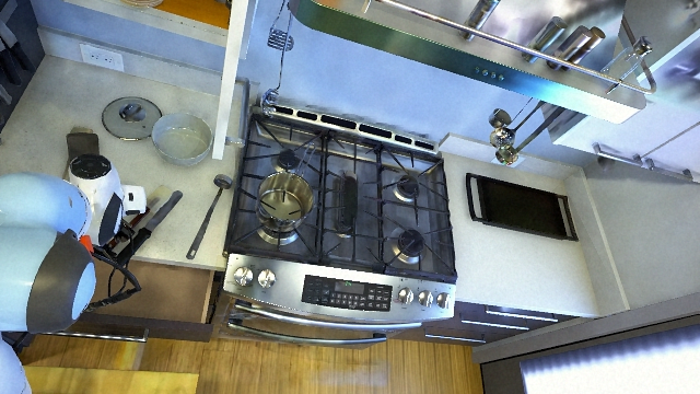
1. Is the metal shaker seen at (557,29) or the saucepan seen at (292,181) the nearer one?
(a) the metal shaker
(b) the saucepan
a
2. Is the point at (470,255) or the hanging utensil seen at (506,136) the nearer one?
(a) the point at (470,255)
(b) the hanging utensil seen at (506,136)
b
3. Given the point at (698,230) and the point at (89,262), return the one farther from the camera.
(a) the point at (89,262)
(b) the point at (698,230)
b
4. Depth reading at the point at (16,104)?
(a) 1.24 m
(b) 2.00 m
a
5. camera to the point at (226,375) distance pls
(a) 1.90 m
(b) 4.08 m
(c) 8.74 m
a
